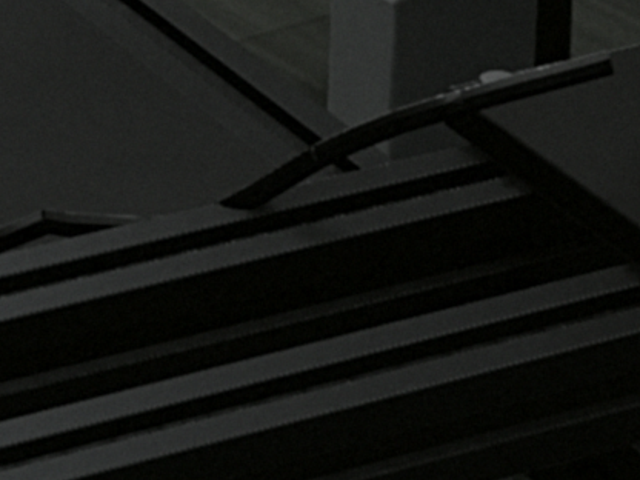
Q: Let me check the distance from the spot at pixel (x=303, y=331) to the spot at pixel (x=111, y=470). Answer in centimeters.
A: 11.8cm.
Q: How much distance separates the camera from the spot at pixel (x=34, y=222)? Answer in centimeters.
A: 118.2cm.
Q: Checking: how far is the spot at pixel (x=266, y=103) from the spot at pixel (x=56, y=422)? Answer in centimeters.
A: 24.1cm.
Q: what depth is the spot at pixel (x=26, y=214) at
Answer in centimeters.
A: 122.4cm.
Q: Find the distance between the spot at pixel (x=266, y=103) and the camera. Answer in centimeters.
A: 130.5cm.
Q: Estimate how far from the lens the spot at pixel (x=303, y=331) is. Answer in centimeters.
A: 117.1cm.
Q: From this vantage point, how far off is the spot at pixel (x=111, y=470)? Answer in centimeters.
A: 106.4cm.
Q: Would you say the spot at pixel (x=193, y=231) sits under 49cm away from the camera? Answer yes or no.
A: No.
